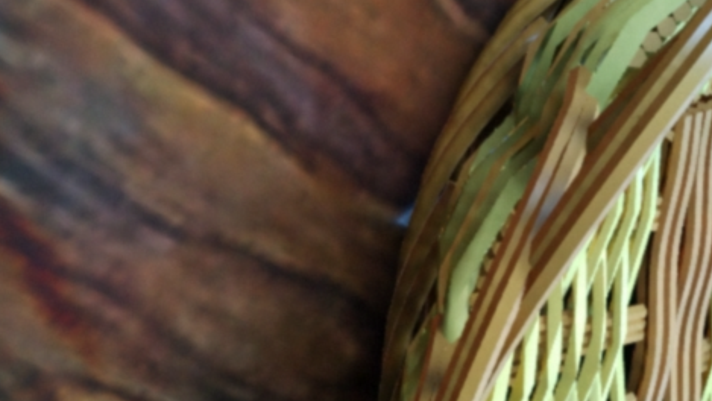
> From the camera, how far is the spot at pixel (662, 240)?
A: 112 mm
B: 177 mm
B
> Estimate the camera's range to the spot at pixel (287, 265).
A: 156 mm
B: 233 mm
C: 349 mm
A
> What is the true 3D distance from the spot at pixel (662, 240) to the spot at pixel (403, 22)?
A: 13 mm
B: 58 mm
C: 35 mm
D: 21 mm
B
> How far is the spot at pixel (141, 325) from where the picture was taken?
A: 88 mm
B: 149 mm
B
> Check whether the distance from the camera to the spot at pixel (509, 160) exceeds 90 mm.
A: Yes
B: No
A
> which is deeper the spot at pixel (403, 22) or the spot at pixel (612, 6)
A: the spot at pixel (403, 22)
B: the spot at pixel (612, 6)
A
